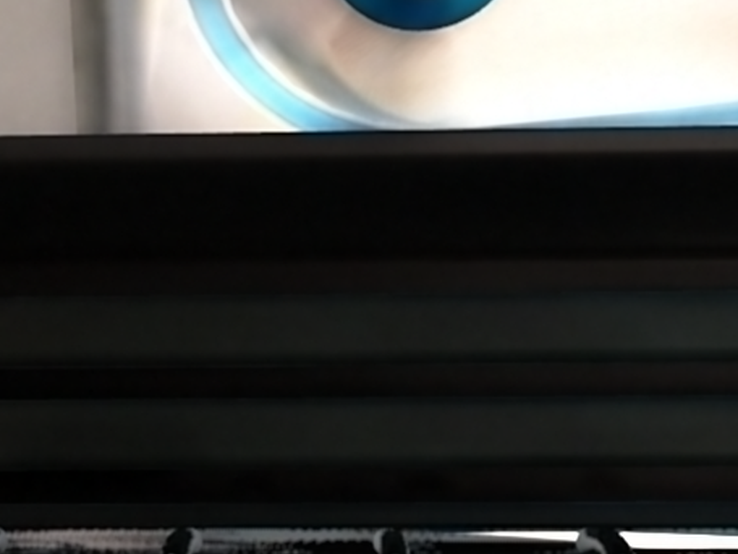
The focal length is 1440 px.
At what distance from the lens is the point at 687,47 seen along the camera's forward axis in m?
0.238

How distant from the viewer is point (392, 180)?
7.34 inches

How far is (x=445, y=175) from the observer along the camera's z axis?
18.5 centimetres

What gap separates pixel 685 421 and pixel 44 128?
11.9cm

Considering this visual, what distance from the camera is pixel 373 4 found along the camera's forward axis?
0.239m

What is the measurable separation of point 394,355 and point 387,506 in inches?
0.80

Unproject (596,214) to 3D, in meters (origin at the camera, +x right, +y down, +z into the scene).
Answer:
(0.031, -0.008, 0.198)

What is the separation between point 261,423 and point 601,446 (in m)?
0.046

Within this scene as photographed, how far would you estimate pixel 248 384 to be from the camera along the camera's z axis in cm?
21.4

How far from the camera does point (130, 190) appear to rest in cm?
19.1

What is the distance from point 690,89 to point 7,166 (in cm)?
11.2

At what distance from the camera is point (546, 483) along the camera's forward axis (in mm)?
209

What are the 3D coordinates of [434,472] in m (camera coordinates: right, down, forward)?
(0.010, 0.029, 0.210)

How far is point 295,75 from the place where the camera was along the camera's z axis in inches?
9.47

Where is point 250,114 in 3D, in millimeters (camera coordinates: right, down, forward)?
(-19, -26, 236)

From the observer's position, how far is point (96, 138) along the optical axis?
0.183 m
